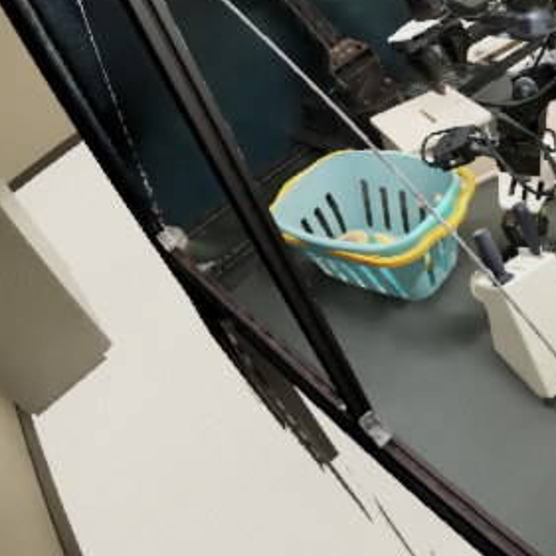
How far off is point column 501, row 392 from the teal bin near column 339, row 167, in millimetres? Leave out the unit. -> 413
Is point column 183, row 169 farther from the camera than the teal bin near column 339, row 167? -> Yes.
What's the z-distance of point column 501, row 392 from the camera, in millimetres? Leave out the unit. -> 592
